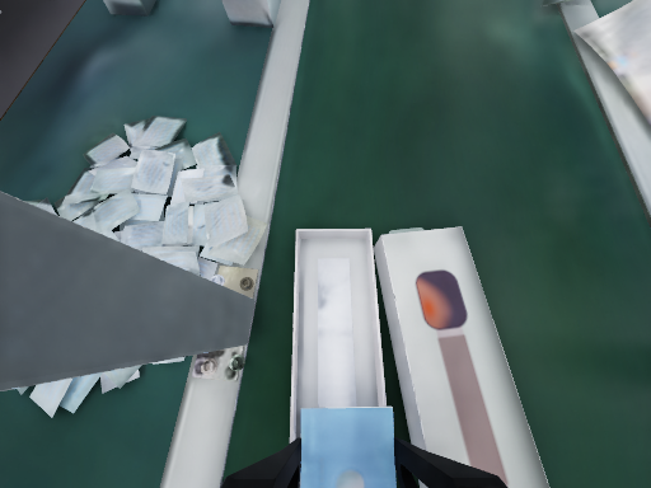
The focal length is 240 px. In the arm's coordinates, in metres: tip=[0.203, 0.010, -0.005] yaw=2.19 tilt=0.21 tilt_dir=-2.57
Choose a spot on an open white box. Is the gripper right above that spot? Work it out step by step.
Open white box: at (355, 360)
Going straight down, the gripper lands at: (343, 428)
Gap right in the picture ≈ 0.011 m
Gap up in the picture ≈ 0.046 m
Picture right, in the arm's axes = (cos(yaw), sin(yaw)) = (cos(2.19), sin(2.19)) = (-0.580, 0.814)
Picture up, in the arm's axes = (-sin(yaw), cos(yaw)) = (-0.814, -0.580)
Move = gap right × picture right + gap up × picture up = 0.011 × (-0.580, 0.814) + 0.046 × (-0.814, -0.580) = (-0.044, -0.018) m
New position = tip + move = (0.203, 0.010) + (-0.044, -0.018) = (0.159, -0.008) m
Distance to move = √((-0.044)² + (-0.018)²) = 0.048 m
Lined up (within 0.02 m)? 0.048 ≥ 0.02, so no
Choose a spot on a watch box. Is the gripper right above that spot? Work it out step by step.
Watch box: at (492, 422)
Going straight down, the gripper lands at: (343, 428)
Gap right in the picture ≈ 0.102 m
Gap up in the picture ≈ 0.010 m
Picture right, in the arm's axes = (cos(yaw), sin(yaw)) = (cos(2.19), sin(2.19)) = (-0.580, 0.814)
Picture up, in the arm's axes = (-sin(yaw), cos(yaw)) = (-0.814, -0.580)
Move = gap right × picture right + gap up × picture up = 0.102 × (-0.580, 0.814) + 0.010 × (-0.814, -0.580) = (-0.067, 0.077) m
New position = tip + move = (0.203, 0.010) + (-0.067, 0.077) = (0.136, 0.087) m
Distance to move = √((-0.067)² + 0.077²) = 0.102 m
Lined up (within 0.02 m)? 0.102 ≥ 0.02, so no
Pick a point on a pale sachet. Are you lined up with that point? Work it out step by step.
Pale sachet: at (148, 176)
Going straight down, the gripper lands at: (343, 428)
Gap right in the picture ≈ -0.200 m
Gap up in the picture ≈ 0.221 m
Picture right, in the arm's axes = (cos(yaw), sin(yaw)) = (cos(2.19), sin(2.19)) = (-0.580, 0.814)
Picture up, in the arm's axes = (-sin(yaw), cos(yaw)) = (-0.814, -0.580)
Move = gap right × picture right + gap up × picture up = -0.200 × (-0.580, 0.814) + 0.221 × (-0.814, -0.580) = (-0.064, -0.291) m
New position = tip + move = (0.203, 0.010) + (-0.064, -0.291) = (0.139, -0.281) m
Distance to move = √((-0.064)² + (-0.291)²) = 0.298 m
Lined up (within 0.02 m)? 0.298 ≥ 0.02, so no
